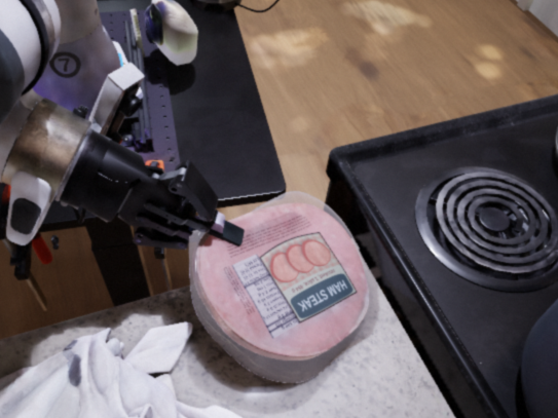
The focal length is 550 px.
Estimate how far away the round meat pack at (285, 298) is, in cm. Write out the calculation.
True size ≈ 18.4 cm
Endpoints: (250, 212), (317, 374)
Apparent size = √((317 - 250)² + (374 - 212)²) = 175 px
Depth = focal length · true size / apparent size = 550 · 18.4 / 175 = 57.8 cm
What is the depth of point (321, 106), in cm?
214.5
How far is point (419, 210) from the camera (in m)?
0.656
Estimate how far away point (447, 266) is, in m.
0.611
